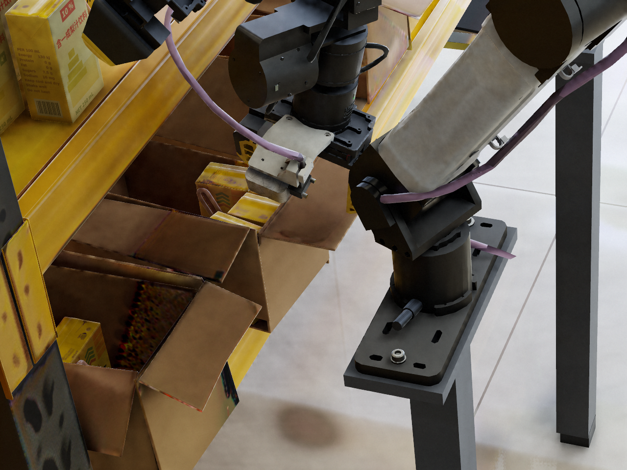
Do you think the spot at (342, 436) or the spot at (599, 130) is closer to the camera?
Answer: the spot at (599, 130)
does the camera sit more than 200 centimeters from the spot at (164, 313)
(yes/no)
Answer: no
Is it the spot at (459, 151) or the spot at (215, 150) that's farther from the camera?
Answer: the spot at (215, 150)
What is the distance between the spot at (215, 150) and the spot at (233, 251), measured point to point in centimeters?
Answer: around 22 centimeters
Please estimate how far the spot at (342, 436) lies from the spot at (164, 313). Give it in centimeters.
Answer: around 59 centimeters
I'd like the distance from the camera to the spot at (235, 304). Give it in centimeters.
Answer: around 143 centimeters
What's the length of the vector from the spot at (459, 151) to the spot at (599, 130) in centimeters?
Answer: around 66 centimeters
